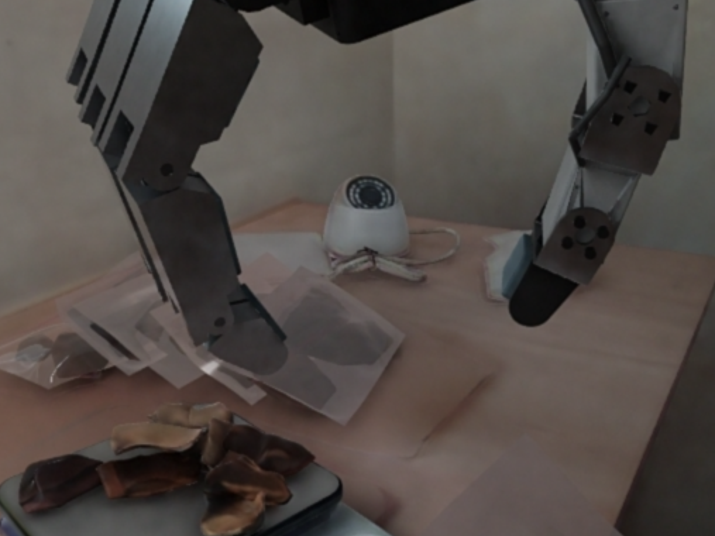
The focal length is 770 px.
Work out how far pixel x=191, y=239 is from the camera's viewpoint. Report lengths in mm. Just the number.
=> 233
Work out how far pixel x=153, y=96 is from the camera's viewpoint. Report lengths in mm. Just the number.
=> 207
Work out how far pixel x=677, y=201 is from the camera's viewpoint. Report lengths in mm. Just the number.
=> 1072
